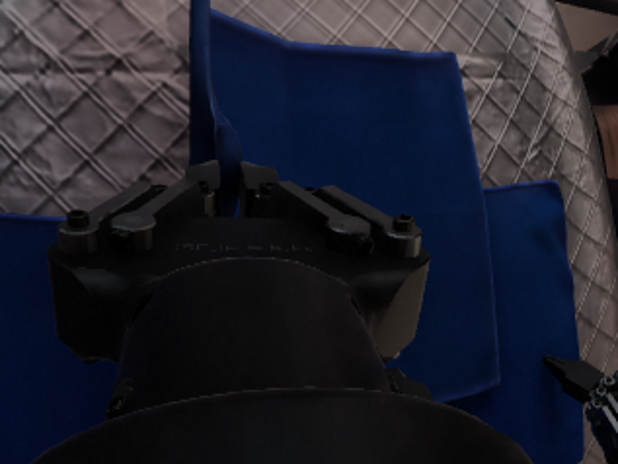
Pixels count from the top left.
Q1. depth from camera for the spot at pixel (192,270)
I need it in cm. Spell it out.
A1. nine centimetres

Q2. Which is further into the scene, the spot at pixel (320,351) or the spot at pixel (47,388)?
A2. the spot at pixel (47,388)

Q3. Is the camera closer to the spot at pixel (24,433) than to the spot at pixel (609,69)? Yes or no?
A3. yes

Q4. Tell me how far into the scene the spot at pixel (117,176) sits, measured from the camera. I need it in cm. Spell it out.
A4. thirty-four centimetres

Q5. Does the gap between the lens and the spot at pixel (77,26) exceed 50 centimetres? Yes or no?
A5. no

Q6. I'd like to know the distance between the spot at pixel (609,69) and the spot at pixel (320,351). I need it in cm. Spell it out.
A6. ninety-four centimetres

